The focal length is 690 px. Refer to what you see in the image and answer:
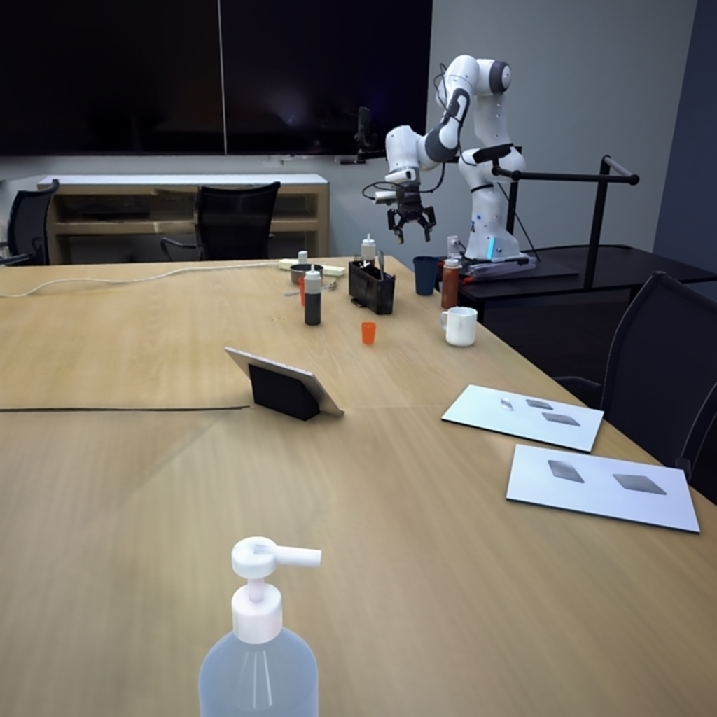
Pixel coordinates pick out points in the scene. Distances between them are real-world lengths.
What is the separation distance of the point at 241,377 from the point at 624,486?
87.5 centimetres

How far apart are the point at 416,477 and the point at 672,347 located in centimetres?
77.4

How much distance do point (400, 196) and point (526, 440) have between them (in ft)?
3.131

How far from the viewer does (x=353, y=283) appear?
7.398ft

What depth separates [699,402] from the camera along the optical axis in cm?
145.9

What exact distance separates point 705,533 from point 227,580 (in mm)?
742

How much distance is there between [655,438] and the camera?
5.376 ft

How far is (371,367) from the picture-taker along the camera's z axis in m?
1.711

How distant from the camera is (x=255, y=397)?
58.41 inches

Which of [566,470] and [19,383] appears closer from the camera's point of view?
[566,470]

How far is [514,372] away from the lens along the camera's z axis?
5.569 feet

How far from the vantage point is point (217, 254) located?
336.7 cm

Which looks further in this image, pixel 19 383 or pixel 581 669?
pixel 19 383

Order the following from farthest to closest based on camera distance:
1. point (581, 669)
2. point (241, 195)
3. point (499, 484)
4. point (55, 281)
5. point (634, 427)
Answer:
1. point (241, 195)
2. point (55, 281)
3. point (634, 427)
4. point (499, 484)
5. point (581, 669)

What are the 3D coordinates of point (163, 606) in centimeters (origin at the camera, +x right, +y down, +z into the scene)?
(-25.6, 32.5, 90.4)

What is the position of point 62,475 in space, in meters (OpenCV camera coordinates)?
(-0.515, 0.203, 1.199)

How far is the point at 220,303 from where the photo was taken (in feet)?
7.164

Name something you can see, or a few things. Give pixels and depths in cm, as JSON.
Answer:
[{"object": "pump bottle", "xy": [255, 684], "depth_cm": 53.4}, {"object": "tablet", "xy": [277, 392], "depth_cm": 143.2}, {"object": "black utensil caddy", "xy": [381, 301], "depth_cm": 209.1}, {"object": "chair", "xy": [239, 237], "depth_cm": 339.0}, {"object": "white rectangular board", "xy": [608, 486], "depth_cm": 119.9}, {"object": "squeeze bottle", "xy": [450, 293], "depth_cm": 216.0}]
